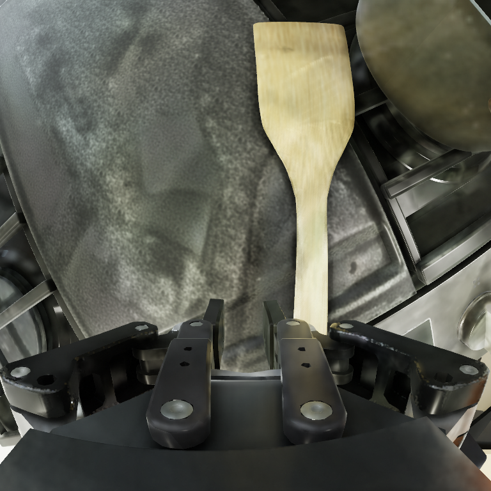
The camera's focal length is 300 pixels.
(1) What's the left/right, up/down, in/out move that gets the jaws onto the range knob at pixel (484,324) in mm? Answer in JSON. Positive means right and up and forward.
Solution: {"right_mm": 203, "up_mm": -33, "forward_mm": 34}
(2) What's the left/right, up/down, in/out move that gets the jaws onto the wooden spatula at pixel (311,105) in mm? Answer in JSON. Positive means right and up and forward.
Solution: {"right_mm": 40, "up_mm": 118, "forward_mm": 21}
(3) What's the left/right, up/down, in/out move that gets the jaws onto point (397,194) in mm? Answer in JSON. Positive means right and up and forward.
Solution: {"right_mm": 98, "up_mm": 68, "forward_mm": 28}
(4) What's the left/right, up/down, in/out move that gets the jaws onto point (157,43) in mm? Answer in JSON. Count right and up and forward as positive.
Solution: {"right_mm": -60, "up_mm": 175, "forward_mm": 36}
